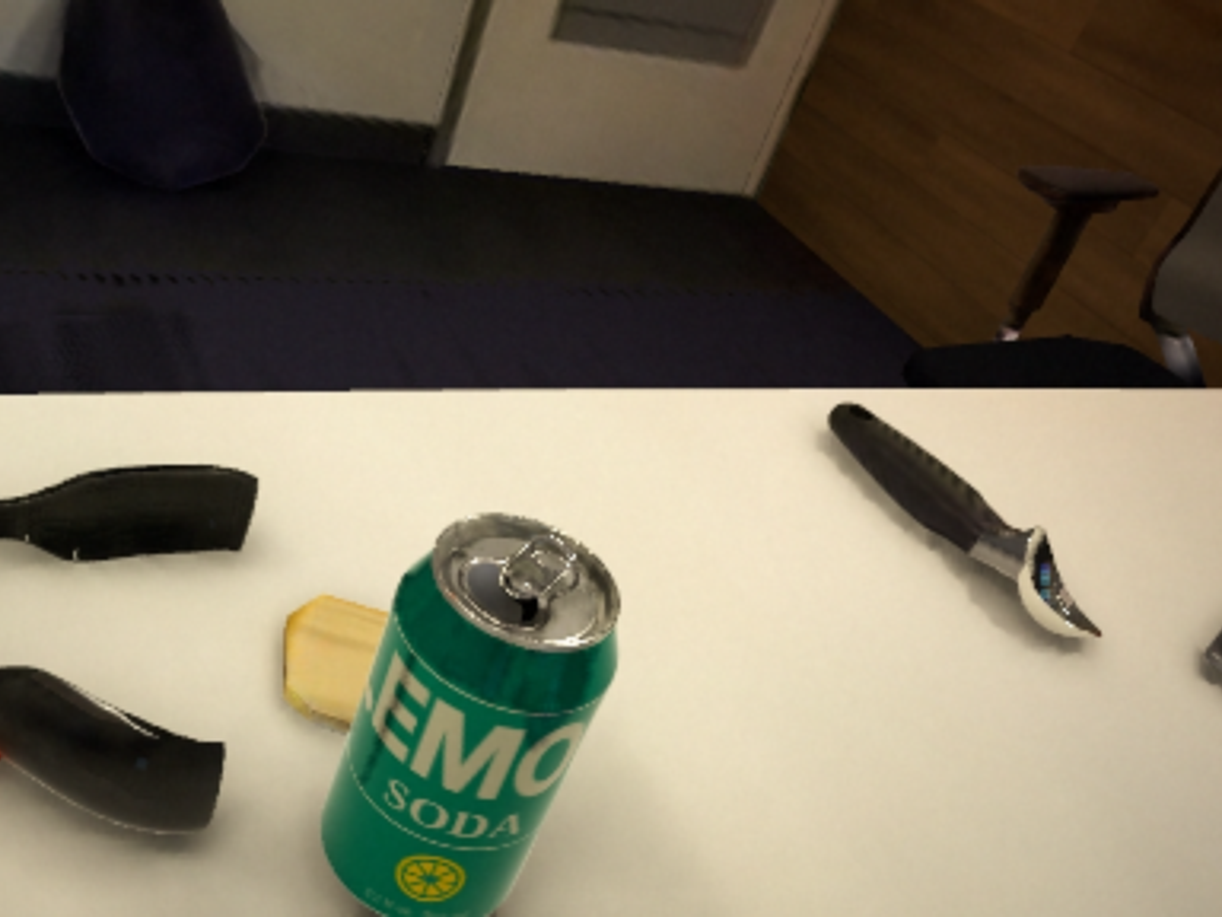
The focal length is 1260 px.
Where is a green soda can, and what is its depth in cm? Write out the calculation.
Position in the image: (459, 753)
Edge pixels: (369, 673), (569, 770)
Size in the image = √((569 − 369)² + (770 − 673)²) = 222 px
Real size ≈ 6.3 cm
Depth = focal length × real size ÷ size in the image = 1260 × 6.3 ÷ 222 = 35.8 cm
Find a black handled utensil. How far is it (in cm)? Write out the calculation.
Position in the image: (1029, 565)
Edge pixels: (836, 407), (1078, 607)
Size in the image = √((1078 − 836)² + (607 − 407)²) = 314 px
Real size ≈ 16.0 cm
Depth = focal length × real size ÷ size in the image = 1260 × 16.0 ÷ 314 = 64.2 cm
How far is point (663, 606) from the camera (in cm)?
55.5
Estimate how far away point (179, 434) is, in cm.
56.2
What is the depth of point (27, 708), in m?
0.373
